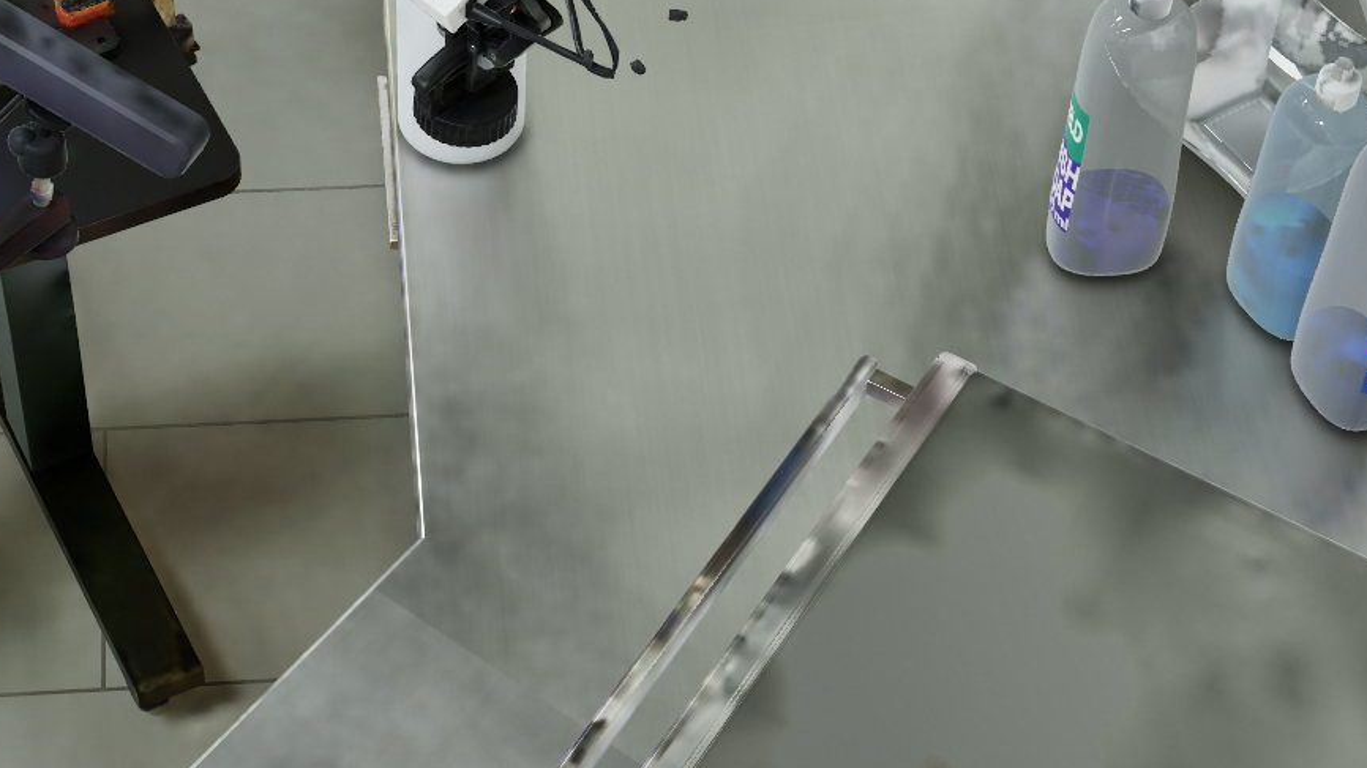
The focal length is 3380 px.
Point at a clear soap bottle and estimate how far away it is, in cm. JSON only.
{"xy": [1149, 68], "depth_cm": 220.2}
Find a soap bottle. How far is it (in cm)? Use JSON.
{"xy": [1356, 328], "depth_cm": 219.5}
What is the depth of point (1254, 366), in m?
2.303
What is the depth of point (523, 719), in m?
2.088
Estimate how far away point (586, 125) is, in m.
2.426
